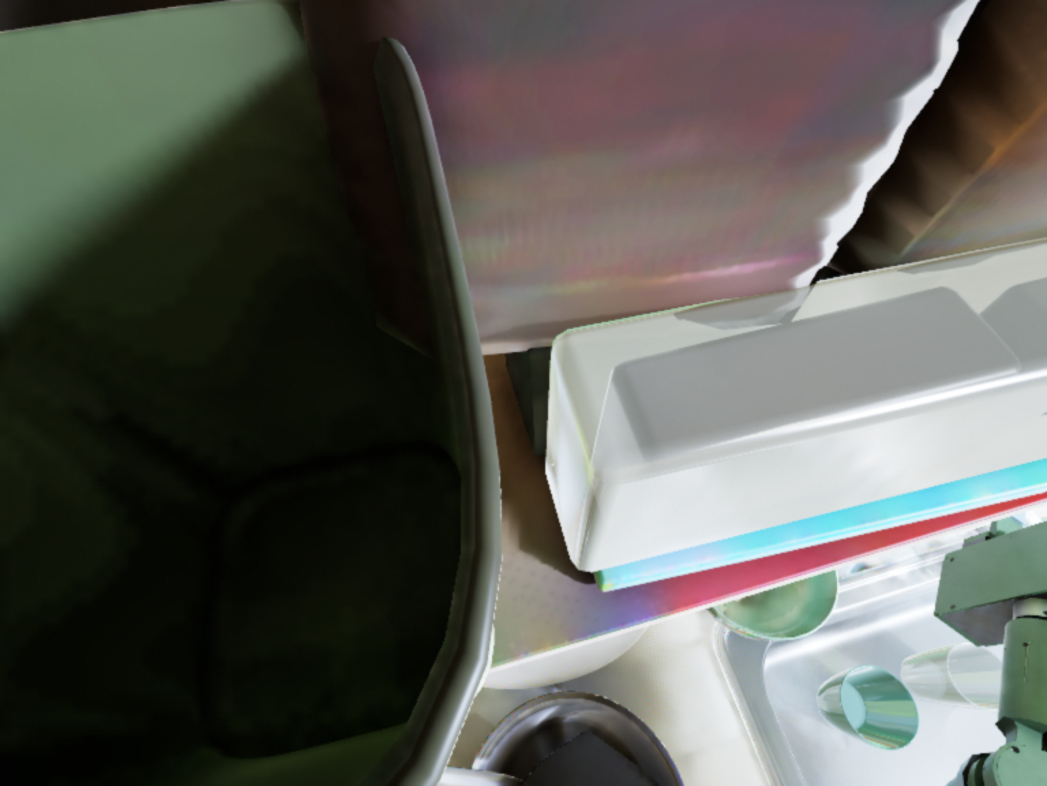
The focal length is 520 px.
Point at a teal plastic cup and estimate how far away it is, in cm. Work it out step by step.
Location: (873, 691)
Endpoints: (854, 738), (888, 671)
Size in the image = sqrt((888 - 854)^2 + (738 - 671)^2) = 75 px
Real size ≈ 8.8 cm
Depth = focal length * real size / size in the image = 520 * 8.8 / 75 = 61.0 cm
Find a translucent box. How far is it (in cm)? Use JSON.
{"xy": [920, 414], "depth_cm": 10.9}
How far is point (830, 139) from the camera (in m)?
0.090
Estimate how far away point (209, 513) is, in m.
0.175
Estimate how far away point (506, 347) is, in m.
0.132
